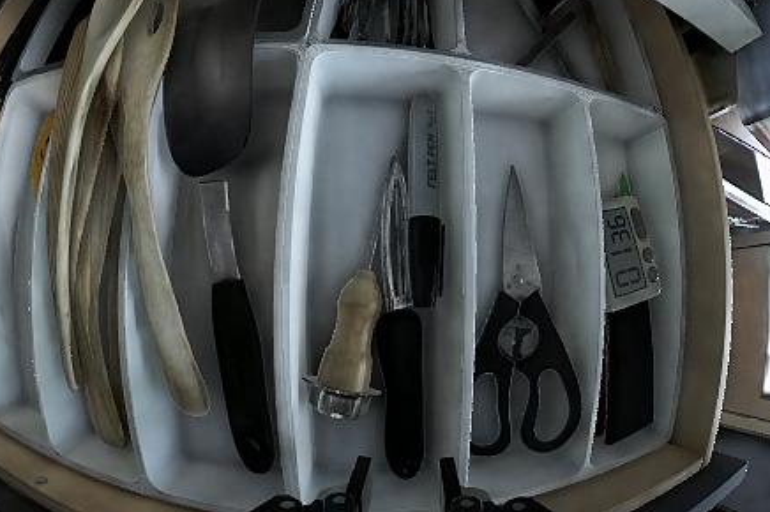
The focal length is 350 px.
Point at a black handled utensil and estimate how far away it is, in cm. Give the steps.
Pixel: (408, 426)
Endpoints: (377, 318), (419, 317)
Span in pixels = √((419 − 377)² + (318 − 317)²) = 42 px
Physical span ≈ 2.4 cm
Distance = focal length × physical span / span in pixels = 350 × 2.4 / 42 = 20.0 cm
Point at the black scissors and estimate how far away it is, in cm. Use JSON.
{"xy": [530, 362], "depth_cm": 20.2}
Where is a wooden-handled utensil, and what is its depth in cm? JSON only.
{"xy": [341, 398], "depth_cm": 16.4}
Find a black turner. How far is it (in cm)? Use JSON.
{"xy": [203, 43], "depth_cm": 15.8}
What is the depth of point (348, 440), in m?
0.193
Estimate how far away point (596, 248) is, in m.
0.199
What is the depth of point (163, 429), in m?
0.152
